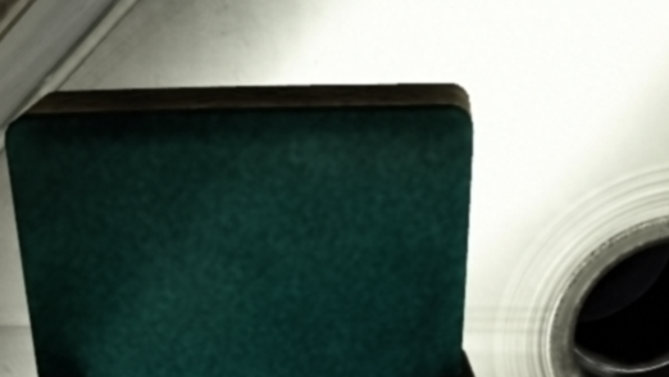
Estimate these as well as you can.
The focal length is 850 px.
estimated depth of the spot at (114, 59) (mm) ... 330
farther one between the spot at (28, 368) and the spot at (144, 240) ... spot at (28, 368)
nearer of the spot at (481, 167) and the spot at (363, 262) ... spot at (363, 262)
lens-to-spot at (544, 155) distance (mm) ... 358
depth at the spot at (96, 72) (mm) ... 331
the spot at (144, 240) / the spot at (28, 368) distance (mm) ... 270
